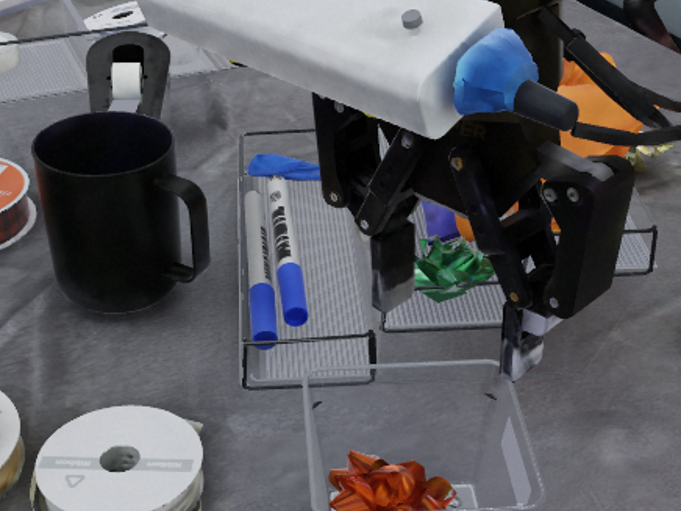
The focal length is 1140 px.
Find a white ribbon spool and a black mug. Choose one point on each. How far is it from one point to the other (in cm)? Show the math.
White ribbon spool: at (142, 455), depth ≈ 57.6 cm
Black mug: at (102, 219), depth ≈ 65.4 cm
Difference in the image plane ≈ 13.0 cm
Depth difference = 65.4 − 57.6 = 7.8 cm
Distance = √(difference in the image plane² + depth difference²) = √(13.0² + 7.8²) = 15.2 cm
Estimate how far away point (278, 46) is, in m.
0.33
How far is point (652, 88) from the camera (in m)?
1.01
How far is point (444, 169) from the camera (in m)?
0.44
